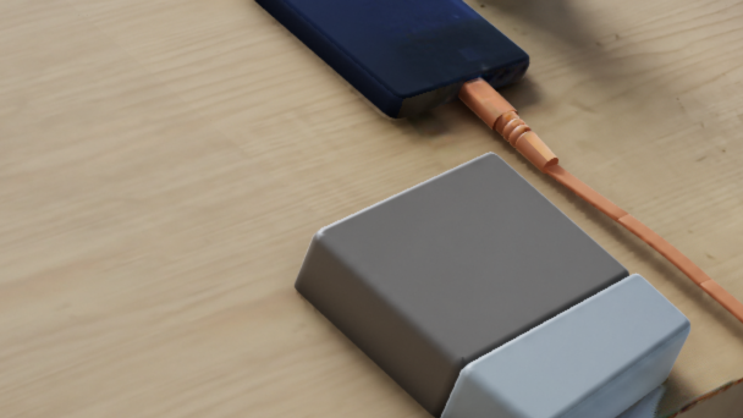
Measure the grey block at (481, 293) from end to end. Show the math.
Physical size ~ 9.9 cm
Endpoints: (381, 200), (613, 417)
Size in pixels = sqrt((613 - 381)**2 + (417 - 200)**2) = 318 px
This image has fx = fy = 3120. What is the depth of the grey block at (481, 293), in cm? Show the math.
Depth = focal length * physical size / size in pixels = 3120 * 9.9 / 318 = 97.1 cm
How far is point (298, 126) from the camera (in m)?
1.027
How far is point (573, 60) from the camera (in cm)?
111.9
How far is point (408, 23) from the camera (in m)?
1.084
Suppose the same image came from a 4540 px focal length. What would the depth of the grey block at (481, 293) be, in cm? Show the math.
Depth = focal length * physical size / size in pixels = 4540 * 9.9 / 318 = 141.3 cm
